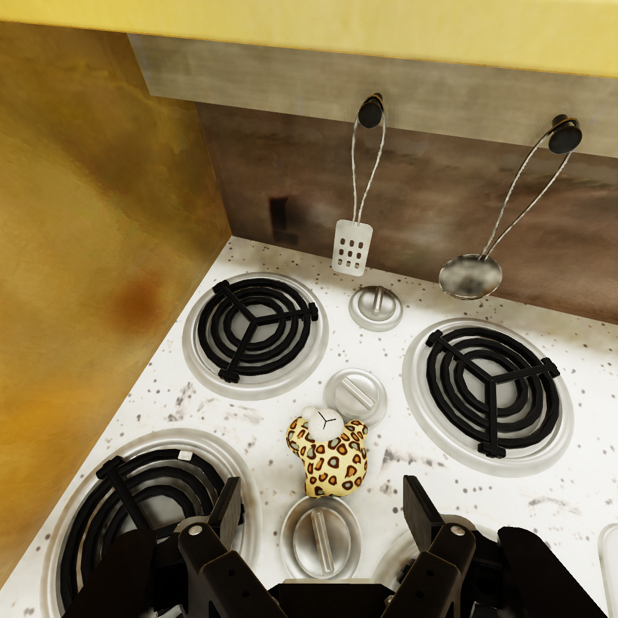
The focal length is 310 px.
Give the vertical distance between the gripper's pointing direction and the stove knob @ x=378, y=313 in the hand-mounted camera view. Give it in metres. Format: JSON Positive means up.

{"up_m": 0.090}

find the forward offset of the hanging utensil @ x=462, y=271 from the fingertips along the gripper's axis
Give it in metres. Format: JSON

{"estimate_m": 0.061}

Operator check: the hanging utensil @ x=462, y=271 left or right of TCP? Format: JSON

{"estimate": "right"}

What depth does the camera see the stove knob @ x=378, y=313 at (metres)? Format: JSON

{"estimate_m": 0.285}

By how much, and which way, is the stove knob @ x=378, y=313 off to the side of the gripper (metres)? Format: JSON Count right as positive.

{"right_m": 0.056}

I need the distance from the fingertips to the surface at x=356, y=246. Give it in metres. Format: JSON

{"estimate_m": 0.160}

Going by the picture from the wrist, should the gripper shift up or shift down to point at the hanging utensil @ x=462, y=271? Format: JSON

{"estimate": "up"}

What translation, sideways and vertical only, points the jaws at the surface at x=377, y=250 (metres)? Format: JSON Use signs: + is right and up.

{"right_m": 0.062, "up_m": 0.152}

